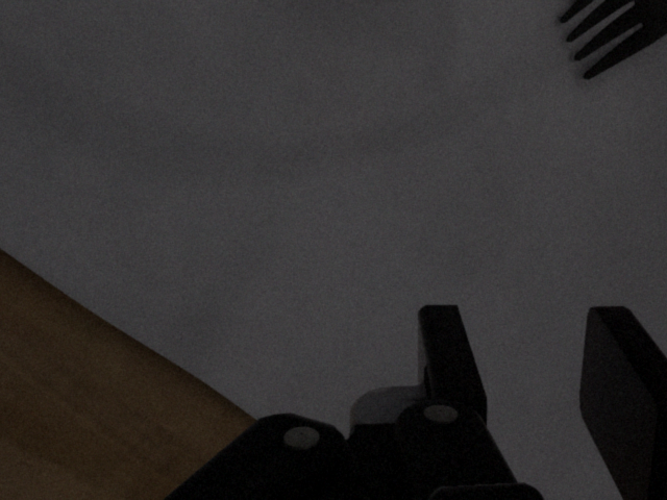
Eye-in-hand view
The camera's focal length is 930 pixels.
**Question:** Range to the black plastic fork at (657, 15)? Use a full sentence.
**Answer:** Along the camera's viewing axis, the black plastic fork at (657, 15) is 0.264 m out.

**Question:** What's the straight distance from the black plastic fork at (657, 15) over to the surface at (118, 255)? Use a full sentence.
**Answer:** The vector from the black plastic fork at (657, 15) to the surface at (118, 255) has a length of 0.164 m.

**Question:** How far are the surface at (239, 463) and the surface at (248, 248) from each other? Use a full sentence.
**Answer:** The actual distance between the surface at (239, 463) and the surface at (248, 248) is close to 0.140 m.

